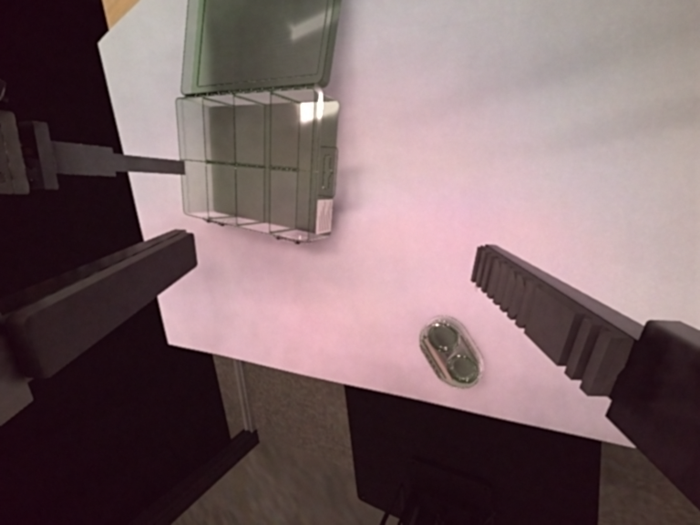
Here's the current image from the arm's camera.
As the crow flies, the surface at (470, 230) to the oval plastic case located at (452, 347) is 9.6 centimetres.
The oval plastic case located at (452, 347) has a depth from the camera of 24.5 centimetres.
The distance from the camera to the surface at (588, 169) comes out to 19.4 centimetres.
The surface at (674, 183) has a depth from the camera of 17.5 centimetres.
In this photo, of the surface at (470, 230) and the surface at (193, 285), the more distant one is the surface at (193, 285).
The surface at (542, 103) appears at a camera distance of 19.9 centimetres.
distance from the surface at (588, 169) to the surface at (193, 285) is roughly 48.3 centimetres
Looking at the surface at (259, 381) and the surface at (12, 34), the camera sits closer to the surface at (12, 34).
